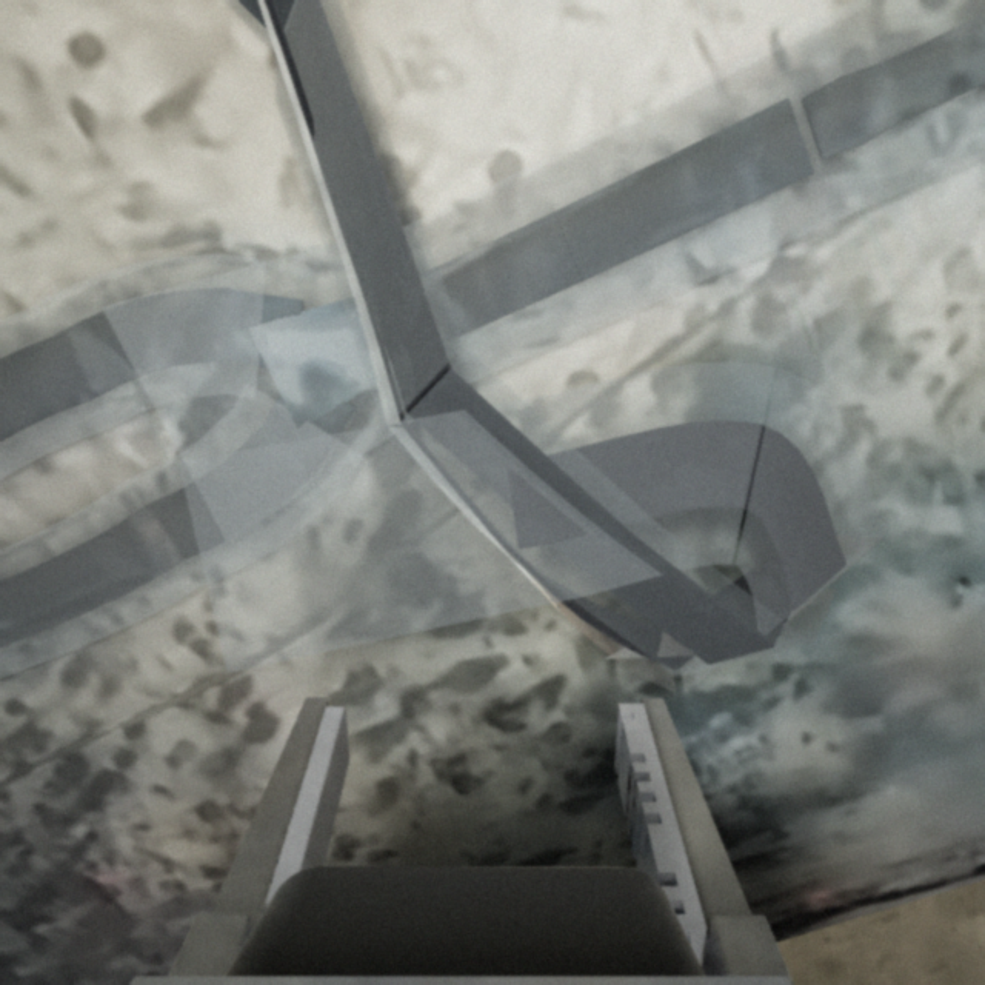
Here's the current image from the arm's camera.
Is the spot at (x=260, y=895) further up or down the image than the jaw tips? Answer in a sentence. In the image, the spot at (x=260, y=895) appears further down.
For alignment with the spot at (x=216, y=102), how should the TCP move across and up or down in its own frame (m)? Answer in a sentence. To center the spot at (x=216, y=102) on the tool axis, the gripper moves 0.092 meters to the left and 0.106 meters up.
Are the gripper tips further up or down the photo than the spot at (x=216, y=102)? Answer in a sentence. The gripper tips are further down in the photo.
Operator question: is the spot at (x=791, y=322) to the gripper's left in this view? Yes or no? No
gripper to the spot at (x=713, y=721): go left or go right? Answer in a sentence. Compared with the jaws, the spot at (x=713, y=721) is off to the right.
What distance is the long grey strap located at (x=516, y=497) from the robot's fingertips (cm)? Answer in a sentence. Measured from the fingertips, the long grey strap located at (x=516, y=497) is 10.3 centimeters away.
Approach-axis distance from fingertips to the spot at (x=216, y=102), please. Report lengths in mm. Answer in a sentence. Ignoring sideways offset, the spot at (x=216, y=102) is ahead of the fingertips along the approach axis by 198 millimeters.
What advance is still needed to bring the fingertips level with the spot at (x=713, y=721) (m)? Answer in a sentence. The approach-axis offset between the TCP and the spot at (x=713, y=721) is 0.168 meters.
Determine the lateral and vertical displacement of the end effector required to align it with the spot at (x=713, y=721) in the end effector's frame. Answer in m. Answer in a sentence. Aligning the claw with the spot at (x=713, y=721) in the gripper frame takes 0.090 meters to the right and 0.123 meters down.
